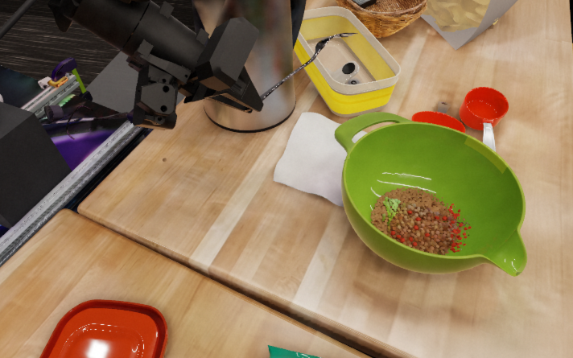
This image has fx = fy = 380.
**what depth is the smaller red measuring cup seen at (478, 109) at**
60.0cm

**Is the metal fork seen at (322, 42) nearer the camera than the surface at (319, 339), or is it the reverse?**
the surface at (319, 339)

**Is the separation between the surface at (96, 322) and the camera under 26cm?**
no

